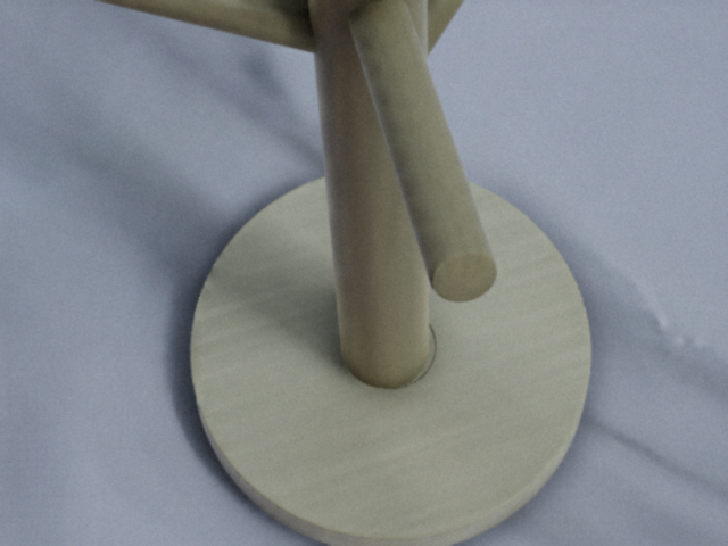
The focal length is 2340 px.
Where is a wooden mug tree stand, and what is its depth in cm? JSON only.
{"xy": [403, 314], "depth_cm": 48.6}
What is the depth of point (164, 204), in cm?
55.4
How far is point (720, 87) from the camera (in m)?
0.565
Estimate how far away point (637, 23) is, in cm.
57.2
